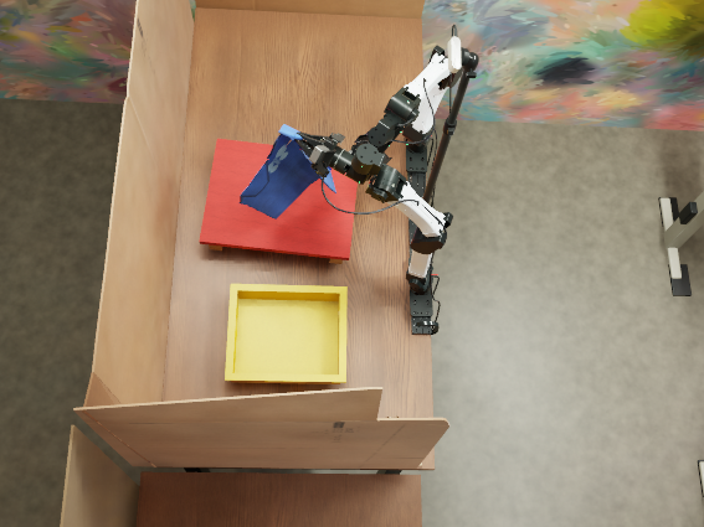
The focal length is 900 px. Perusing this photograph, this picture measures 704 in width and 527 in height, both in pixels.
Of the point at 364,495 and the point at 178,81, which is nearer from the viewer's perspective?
the point at 364,495

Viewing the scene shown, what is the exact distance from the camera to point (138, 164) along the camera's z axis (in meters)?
2.324

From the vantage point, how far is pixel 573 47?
345.1 centimetres

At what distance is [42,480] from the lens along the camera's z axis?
3.278 meters

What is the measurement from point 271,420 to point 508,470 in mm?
1638

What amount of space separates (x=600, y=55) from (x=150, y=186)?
75.47 inches

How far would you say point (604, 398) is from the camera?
352.1 centimetres

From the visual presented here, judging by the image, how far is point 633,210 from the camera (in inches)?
151.21

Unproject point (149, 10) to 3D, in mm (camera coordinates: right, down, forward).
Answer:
(-543, -680, 2439)

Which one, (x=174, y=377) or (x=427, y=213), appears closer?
(x=427, y=213)

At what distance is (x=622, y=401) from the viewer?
3.522m

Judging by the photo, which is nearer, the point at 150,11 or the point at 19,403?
the point at 150,11

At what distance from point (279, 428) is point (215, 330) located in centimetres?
74.4

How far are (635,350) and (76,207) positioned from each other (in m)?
2.322

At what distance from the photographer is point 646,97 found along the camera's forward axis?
12.351ft

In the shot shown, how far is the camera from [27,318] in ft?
11.480

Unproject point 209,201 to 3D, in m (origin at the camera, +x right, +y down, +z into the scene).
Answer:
(-0.441, -0.192, 2.806)
